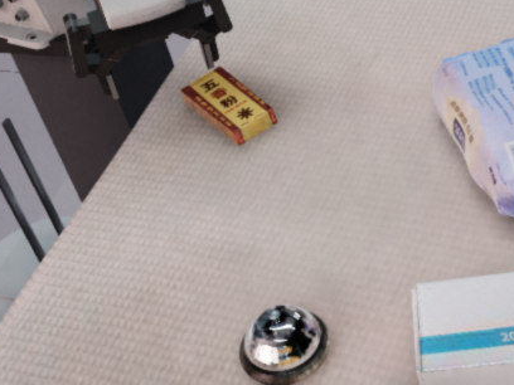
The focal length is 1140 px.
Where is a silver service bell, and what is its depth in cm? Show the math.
Position in the image: (286, 351)
Edge pixels: (239, 344), (329, 344)
Size in pixels = 329 - 239 = 90 px
Actual size: about 8.3 cm
Distance from the camera = focal length * actual size / size in pixels = 1140 * 8.3 / 90 = 105.1 cm
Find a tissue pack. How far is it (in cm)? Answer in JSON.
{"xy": [510, 86], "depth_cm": 114.0}
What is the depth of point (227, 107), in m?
1.268
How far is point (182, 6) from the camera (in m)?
0.900
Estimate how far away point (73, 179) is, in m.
1.647
